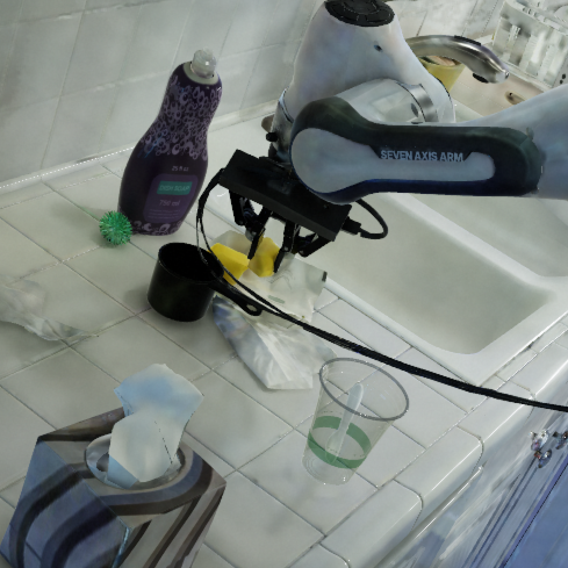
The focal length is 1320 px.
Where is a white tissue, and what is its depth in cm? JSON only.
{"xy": [162, 417], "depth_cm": 105.1}
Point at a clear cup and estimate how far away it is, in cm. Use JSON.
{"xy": [335, 452], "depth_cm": 129.7}
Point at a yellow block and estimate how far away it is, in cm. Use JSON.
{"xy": [268, 258], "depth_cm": 151.0}
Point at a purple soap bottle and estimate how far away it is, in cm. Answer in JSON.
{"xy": [165, 146], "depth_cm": 154.1}
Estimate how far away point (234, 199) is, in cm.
147.0
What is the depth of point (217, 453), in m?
1.31
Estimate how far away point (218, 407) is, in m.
1.38
